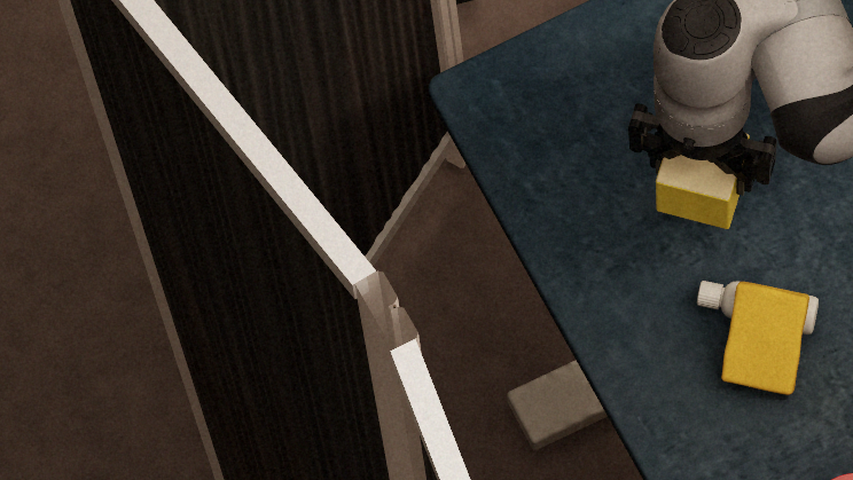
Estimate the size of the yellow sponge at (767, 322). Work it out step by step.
Physical span ≈ 9.8 cm
Edge pixels: (756, 388), (774, 287)
Span in pixels = √((774 - 756)² + (388 - 287)²) = 103 px
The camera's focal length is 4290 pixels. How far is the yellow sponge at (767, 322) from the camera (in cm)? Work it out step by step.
Depth = focal length · physical span / span in pixels = 4290 · 9.8 / 103 = 408.2 cm
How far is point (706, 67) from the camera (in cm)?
377.9
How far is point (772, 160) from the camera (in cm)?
400.5
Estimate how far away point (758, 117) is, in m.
4.217
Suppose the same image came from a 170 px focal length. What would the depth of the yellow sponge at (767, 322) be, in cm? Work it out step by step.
Depth = focal length · physical span / span in pixels = 170 · 9.8 / 103 = 16.2 cm
